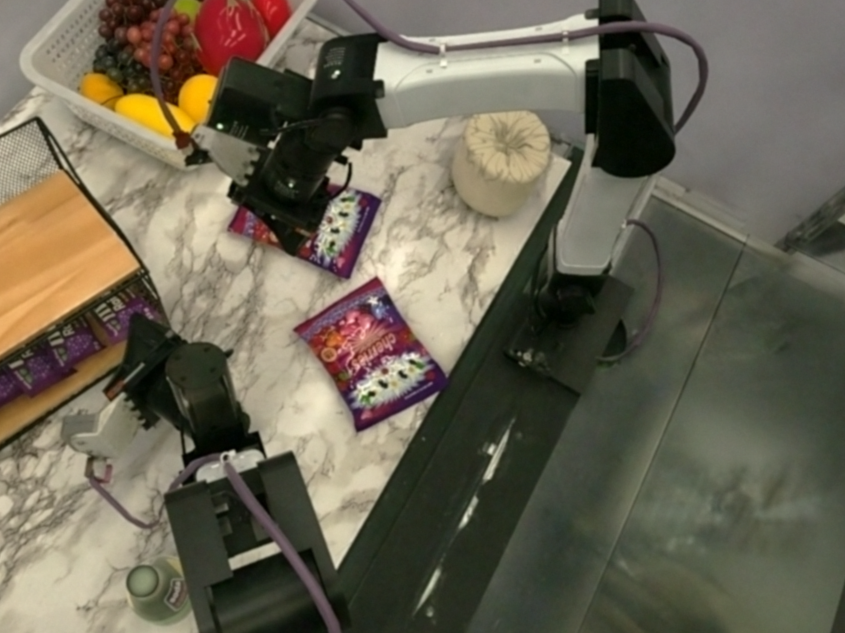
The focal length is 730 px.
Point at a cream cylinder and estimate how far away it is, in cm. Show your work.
Location: (516, 143)
Edges: (458, 144), (540, 175)
Size in pixels = sqrt((540 - 458)^2 + (175 - 144)^2) = 88 px
Actual size: about 12.0 cm
Depth = focal length * actual size / size in pixels = 730 * 12.0 / 88 = 99.5 cm
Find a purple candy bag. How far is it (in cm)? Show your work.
Location: (385, 368)
Edges: (336, 301), (405, 409)
Size in pixels = sqrt((405 - 336)^2 + (409 - 301)^2) = 128 px
Actual size: about 16.6 cm
Depth = focal length * actual size / size in pixels = 730 * 16.6 / 128 = 94.7 cm
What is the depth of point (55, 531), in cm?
82.1
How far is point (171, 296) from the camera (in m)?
0.94
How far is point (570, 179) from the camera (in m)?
1.10
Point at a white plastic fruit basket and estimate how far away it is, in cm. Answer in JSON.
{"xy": [38, 66], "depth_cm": 93.5}
